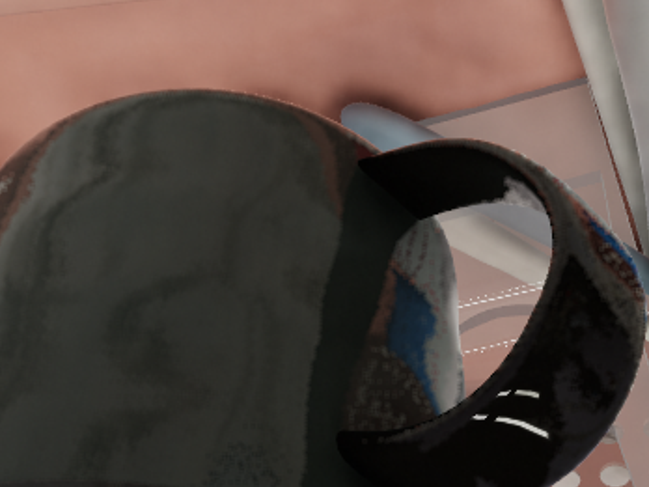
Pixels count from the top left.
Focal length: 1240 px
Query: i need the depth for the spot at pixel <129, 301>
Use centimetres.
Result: 15 centimetres or so.
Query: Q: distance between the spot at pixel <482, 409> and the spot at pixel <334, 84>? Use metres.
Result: Straight line: 0.20 metres.
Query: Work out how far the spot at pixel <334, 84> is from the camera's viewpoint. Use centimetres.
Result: It's roughly 32 centimetres from the lens.
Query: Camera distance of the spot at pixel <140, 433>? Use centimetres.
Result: Roughly 14 centimetres from the viewpoint.
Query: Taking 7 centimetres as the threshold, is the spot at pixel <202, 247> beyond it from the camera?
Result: Yes
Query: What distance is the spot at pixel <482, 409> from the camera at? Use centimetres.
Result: 13 centimetres from the camera.
